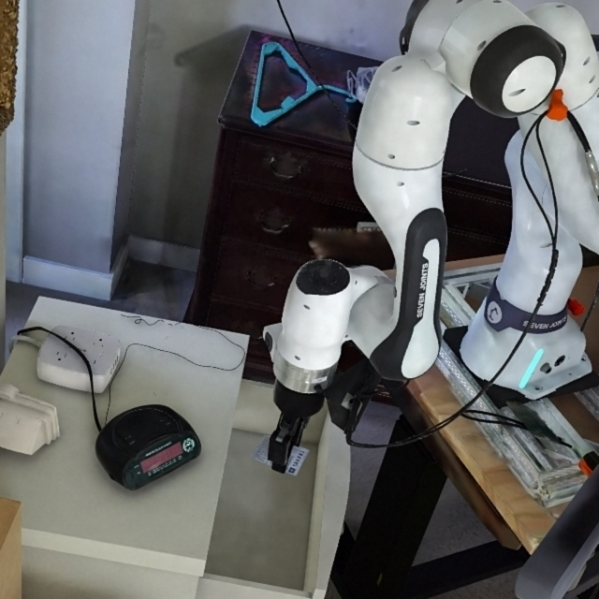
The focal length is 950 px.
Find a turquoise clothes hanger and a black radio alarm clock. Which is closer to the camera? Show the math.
Turquoise clothes hanger: pixel (289, 103), depth ≈ 204.8 cm
Black radio alarm clock: pixel (165, 433), depth ≈ 131.8 cm
Depths: 131.8 < 204.8
Closer: black radio alarm clock
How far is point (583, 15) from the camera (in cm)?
223.1
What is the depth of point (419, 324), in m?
1.208
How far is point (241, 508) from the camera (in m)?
1.534
